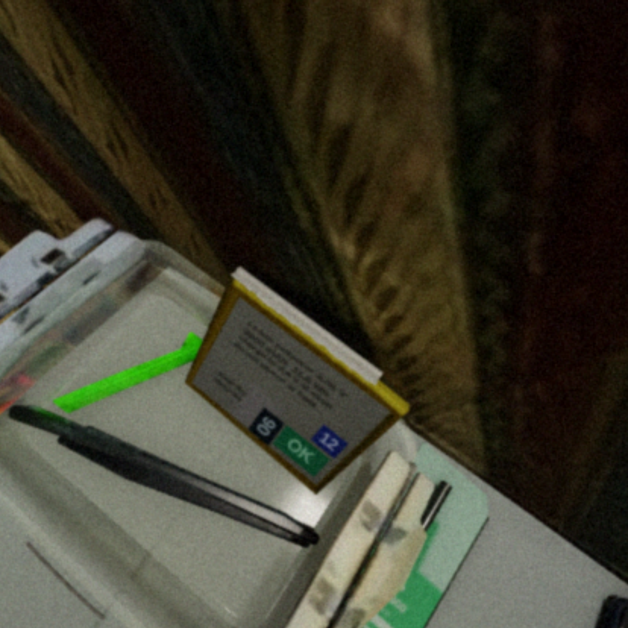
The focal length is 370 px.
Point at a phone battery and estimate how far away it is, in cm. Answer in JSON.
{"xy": [345, 404], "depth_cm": 15.6}
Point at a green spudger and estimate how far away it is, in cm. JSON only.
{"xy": [166, 364], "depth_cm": 19.5}
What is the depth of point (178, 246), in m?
0.195
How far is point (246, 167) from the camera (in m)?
0.117
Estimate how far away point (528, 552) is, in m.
0.180
